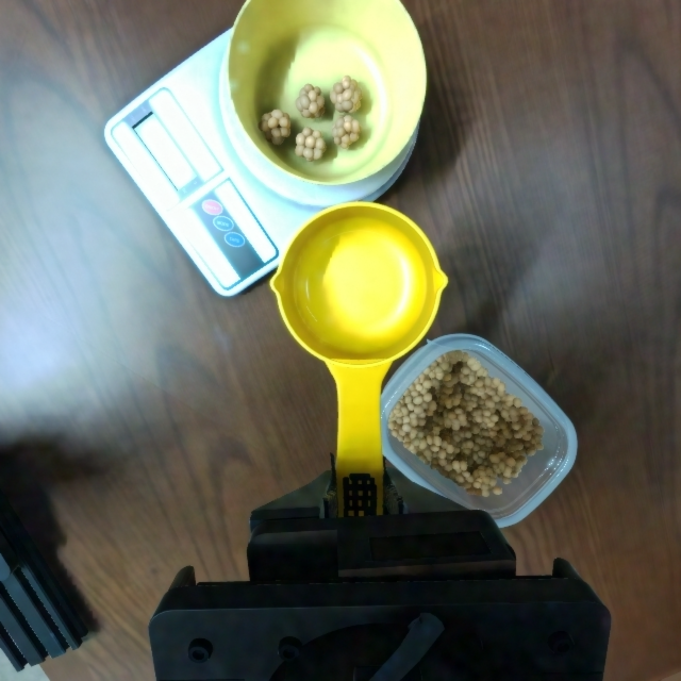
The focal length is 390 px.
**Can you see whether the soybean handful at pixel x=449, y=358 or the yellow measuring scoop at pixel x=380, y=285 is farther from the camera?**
soybean handful

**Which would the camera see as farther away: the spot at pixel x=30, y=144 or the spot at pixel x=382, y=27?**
spot at pixel x=30, y=144

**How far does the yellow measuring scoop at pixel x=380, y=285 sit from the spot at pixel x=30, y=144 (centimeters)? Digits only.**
30.6

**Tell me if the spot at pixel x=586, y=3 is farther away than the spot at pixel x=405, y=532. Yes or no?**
yes

